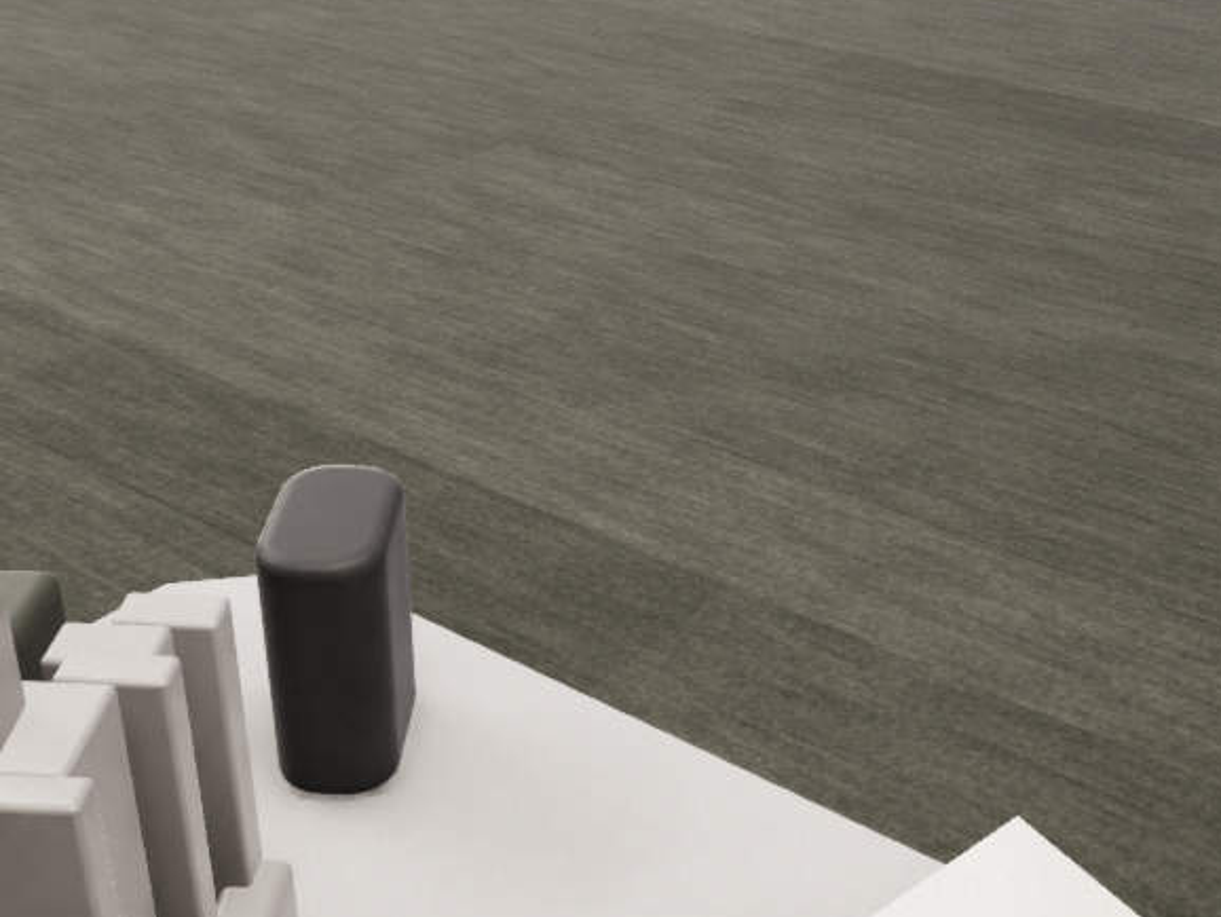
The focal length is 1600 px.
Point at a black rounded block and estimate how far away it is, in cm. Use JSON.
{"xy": [345, 575], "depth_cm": 53.7}
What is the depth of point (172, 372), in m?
2.083
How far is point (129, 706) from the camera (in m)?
0.410
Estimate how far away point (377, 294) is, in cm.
232.8
